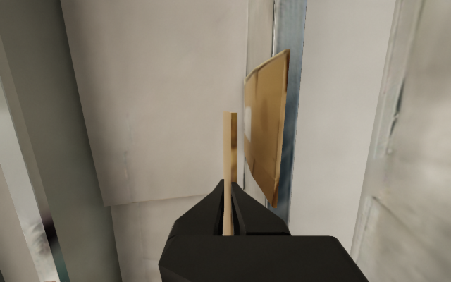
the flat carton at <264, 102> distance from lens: 19.4 cm
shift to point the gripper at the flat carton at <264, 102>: Right 5.3 cm and up 7.0 cm
